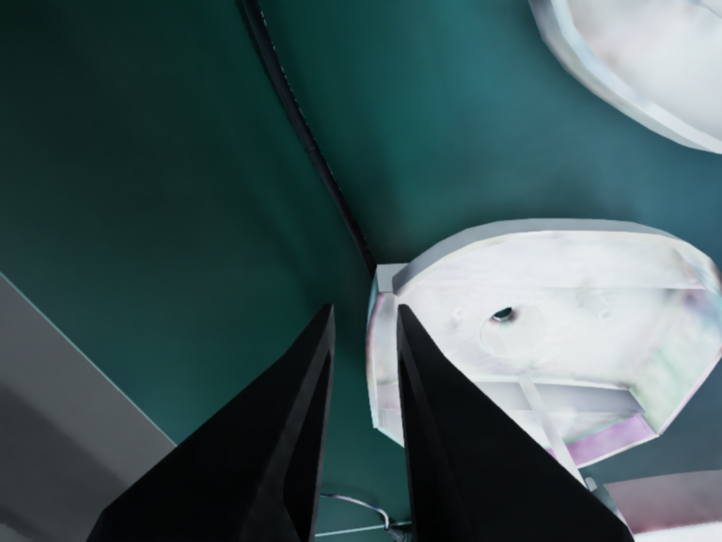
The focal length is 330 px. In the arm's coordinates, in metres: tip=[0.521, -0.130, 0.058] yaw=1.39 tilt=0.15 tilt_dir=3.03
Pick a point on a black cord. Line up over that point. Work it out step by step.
Black cord: pixel (254, 17)
Where the gripper would land: (366, 283)
Error right in the picture ≈ -0.028 m
Error up in the picture ≈ 0.085 m
Picture right, in the arm's axes = (cos(yaw), sin(yaw)) = (cos(1.39), sin(1.39)) = (0.180, 0.984)
Picture up, in the arm's axes = (-sin(yaw), cos(yaw)) = (-0.984, 0.180)
Move = error right * picture right + error up * picture up = -0.028 * (0.180, 0.984) + 0.085 * (-0.984, 0.180) = (-0.089, -0.012) m
Goal = tip + move = (0.521, -0.130) + (-0.089, -0.012) = (0.432, -0.142) m
Length of the move = sqrt((-0.089)^2 + (-0.012)^2) = 0.090 m
Lined up before moving (within 0.02 m)? 0.090 >= 0.02, so no
